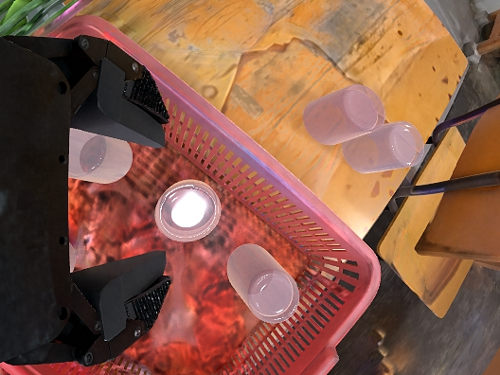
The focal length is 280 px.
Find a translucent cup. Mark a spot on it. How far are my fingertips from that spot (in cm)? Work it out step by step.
Where the fingertips would meet: pixel (168, 199), depth ≈ 19.9 cm
Translucent cup: pixel (196, 202), depth ≈ 22.2 cm
Ahead = object depth - fingertip depth = 22.2 - 19.9 = 2.3 cm
Right of the fingertips ≈ 1.6 cm
Down from the fingertips ≈ 0.2 cm
Distance = √(ahead² + right² + down²) = √(2.3² + 1.6² + 0.2²) = 2.8 cm
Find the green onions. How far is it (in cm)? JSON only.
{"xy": [68, 11], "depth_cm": 15.0}
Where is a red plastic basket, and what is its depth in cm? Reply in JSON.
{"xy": [192, 334], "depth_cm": 31.4}
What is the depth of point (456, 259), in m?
0.631
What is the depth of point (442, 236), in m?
0.348
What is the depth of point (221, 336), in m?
0.322
